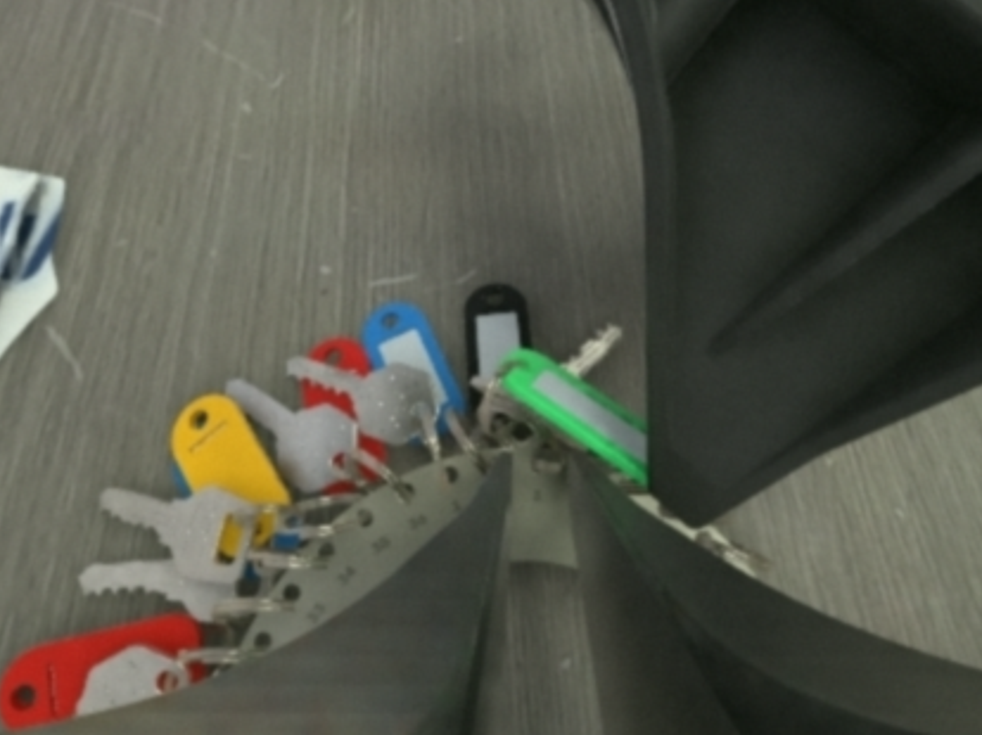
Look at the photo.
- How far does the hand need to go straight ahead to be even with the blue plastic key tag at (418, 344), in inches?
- 2.0 in in the pointing direction.
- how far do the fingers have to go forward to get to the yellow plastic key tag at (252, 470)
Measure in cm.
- 0.9 cm or so.
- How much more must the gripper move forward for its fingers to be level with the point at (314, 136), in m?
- About 0.132 m.
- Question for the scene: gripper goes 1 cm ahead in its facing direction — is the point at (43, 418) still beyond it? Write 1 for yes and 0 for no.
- 1
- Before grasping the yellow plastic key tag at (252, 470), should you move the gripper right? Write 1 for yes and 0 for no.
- 0
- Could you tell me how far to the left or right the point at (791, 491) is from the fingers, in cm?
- Just about 8.0 cm right.
